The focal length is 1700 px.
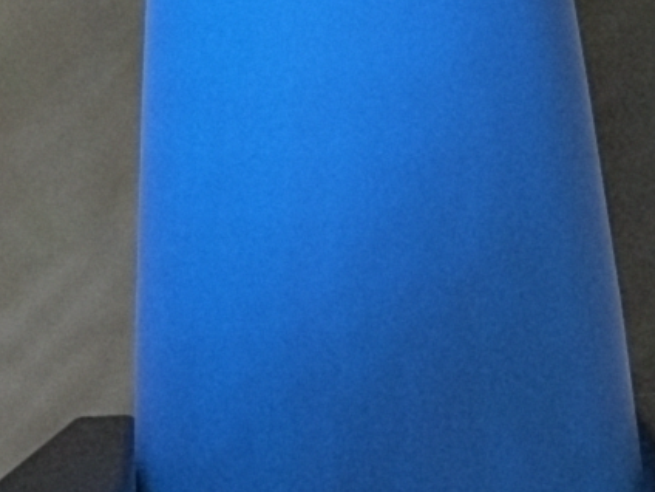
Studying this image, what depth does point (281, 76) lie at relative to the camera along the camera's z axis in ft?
0.318

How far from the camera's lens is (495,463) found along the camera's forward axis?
0.088 meters

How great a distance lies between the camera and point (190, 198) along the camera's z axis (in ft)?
0.321

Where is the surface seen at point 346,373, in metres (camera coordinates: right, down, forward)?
(0.001, 0.007, 0.089)

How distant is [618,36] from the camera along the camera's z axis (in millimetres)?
179

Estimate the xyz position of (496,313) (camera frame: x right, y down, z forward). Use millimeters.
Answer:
(9, 4, 92)

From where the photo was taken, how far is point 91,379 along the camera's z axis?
182 millimetres

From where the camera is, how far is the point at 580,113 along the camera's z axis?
0.103 metres

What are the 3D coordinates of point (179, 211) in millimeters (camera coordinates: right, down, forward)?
(-9, -2, 98)

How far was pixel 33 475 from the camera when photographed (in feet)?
0.311

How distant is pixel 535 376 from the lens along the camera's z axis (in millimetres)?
91

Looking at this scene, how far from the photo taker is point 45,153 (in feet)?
0.634
